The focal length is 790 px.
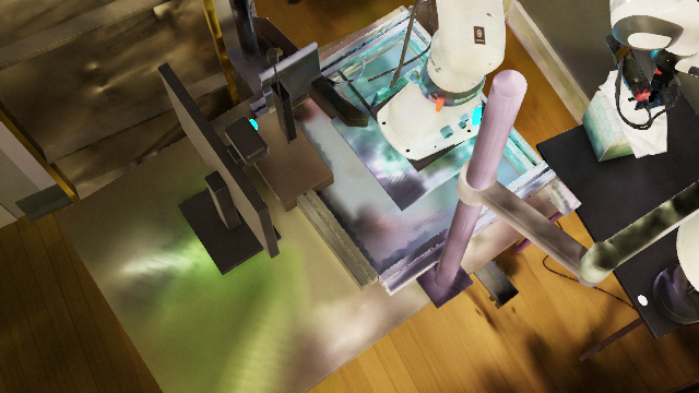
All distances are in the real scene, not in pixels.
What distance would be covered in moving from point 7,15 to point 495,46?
103.2 centimetres

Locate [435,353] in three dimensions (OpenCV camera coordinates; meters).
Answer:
(0.242, 0.443, 2.231)

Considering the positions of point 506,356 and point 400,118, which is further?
point 506,356

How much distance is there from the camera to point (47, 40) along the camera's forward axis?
1726 mm

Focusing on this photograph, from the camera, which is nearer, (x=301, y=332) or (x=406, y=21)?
(x=301, y=332)

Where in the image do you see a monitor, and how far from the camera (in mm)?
[221, 222], 1607 mm

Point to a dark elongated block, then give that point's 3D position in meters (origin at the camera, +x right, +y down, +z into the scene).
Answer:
[318, 90], at (-0.065, -0.223, 1.650)

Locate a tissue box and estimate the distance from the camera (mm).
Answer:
(599, 132), 1684 mm

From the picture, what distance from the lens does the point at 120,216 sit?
162.3 centimetres

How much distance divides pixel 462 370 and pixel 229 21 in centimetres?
114.7

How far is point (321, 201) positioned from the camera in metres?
1.586

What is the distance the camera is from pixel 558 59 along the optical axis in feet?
8.149

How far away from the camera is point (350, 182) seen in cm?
165.0

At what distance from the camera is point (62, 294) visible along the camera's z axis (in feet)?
7.572

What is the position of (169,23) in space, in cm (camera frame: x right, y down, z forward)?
(-43.5, -41.9, 191.3)

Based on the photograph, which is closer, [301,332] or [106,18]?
[301,332]

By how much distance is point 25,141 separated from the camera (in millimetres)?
1971

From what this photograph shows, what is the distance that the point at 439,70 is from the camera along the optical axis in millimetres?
1457

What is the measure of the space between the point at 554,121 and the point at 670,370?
0.821 metres

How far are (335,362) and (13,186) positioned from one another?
1233 mm
